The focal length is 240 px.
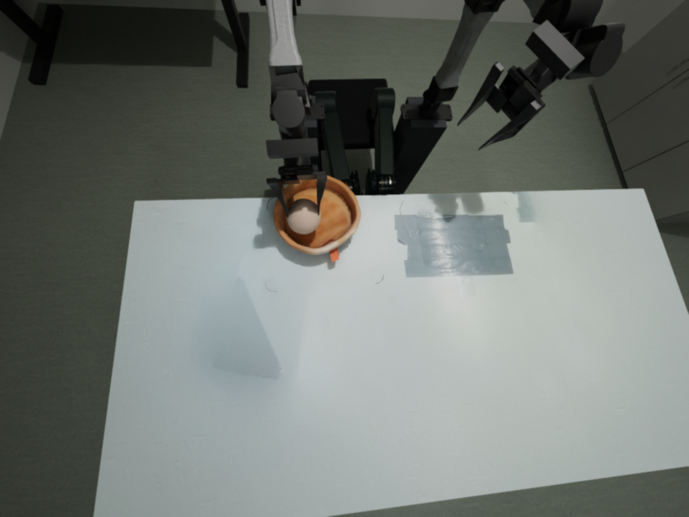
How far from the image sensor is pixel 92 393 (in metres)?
1.227

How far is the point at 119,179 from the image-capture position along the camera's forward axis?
1480 mm

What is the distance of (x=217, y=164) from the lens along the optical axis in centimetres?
154.9

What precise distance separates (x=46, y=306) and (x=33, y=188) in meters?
0.737

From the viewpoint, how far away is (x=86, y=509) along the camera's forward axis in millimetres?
1124

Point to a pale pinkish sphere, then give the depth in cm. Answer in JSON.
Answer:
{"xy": [301, 224], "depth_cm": 56.6}

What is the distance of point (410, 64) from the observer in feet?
6.062

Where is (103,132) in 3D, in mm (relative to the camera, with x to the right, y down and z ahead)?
(-1551, -809, 1538)

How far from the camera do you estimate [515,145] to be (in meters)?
1.757

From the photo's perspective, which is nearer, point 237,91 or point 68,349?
point 68,349

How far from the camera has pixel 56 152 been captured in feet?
4.878

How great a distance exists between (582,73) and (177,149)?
192.1cm

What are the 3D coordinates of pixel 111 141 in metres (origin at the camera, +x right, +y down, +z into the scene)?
(-1.495, -0.753, 1.530)

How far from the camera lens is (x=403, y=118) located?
0.914 metres

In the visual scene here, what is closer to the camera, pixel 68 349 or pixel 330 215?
pixel 330 215

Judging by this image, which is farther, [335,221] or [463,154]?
[463,154]

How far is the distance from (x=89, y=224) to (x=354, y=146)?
5.283 feet

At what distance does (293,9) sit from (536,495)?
2283 mm
